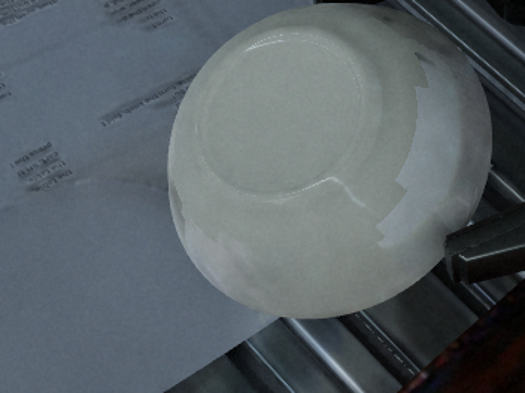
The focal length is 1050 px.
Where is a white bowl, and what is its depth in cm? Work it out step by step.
Location: (302, 189)
Endpoints: (168, 160), (490, 160)
Size in the image = 490 - 168 = 322 px
Real size: about 8.9 cm
Depth = focal length * real size / size in the image = 1050 * 8.9 / 322 = 29.0 cm
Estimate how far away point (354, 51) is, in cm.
27.8
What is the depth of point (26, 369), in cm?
35.8
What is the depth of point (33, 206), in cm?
39.2
